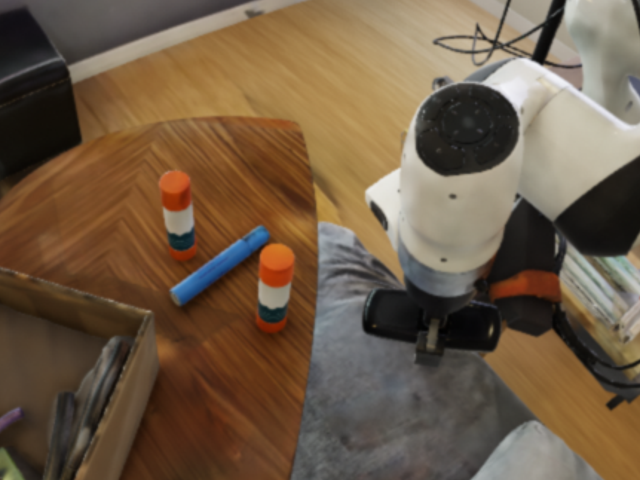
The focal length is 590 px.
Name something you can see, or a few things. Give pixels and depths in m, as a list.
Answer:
- glue stick [186,250]: 0.574 m

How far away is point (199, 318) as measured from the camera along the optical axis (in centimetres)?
55.0

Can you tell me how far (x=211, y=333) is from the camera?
1.776 ft

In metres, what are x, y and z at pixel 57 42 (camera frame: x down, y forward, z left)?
(-0.767, 2.035, 1.007)

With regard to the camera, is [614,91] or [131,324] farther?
[614,91]

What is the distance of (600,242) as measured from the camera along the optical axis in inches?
15.48

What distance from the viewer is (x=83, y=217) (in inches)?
23.88

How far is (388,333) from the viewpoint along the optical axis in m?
0.653

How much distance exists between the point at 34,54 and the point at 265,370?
1.561 meters

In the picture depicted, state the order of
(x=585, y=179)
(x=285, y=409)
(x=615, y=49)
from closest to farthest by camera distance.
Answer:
(x=585, y=179) < (x=285, y=409) < (x=615, y=49)

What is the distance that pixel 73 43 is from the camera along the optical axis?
2.093m

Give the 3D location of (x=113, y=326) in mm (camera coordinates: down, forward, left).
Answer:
(72, 457, 167)

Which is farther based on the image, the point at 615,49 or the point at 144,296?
the point at 615,49

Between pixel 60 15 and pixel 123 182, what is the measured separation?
1705mm

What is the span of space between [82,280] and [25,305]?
8.9cm

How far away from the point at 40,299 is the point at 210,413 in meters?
0.176

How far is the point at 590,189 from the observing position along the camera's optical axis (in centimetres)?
38.4

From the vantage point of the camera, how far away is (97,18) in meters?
2.089
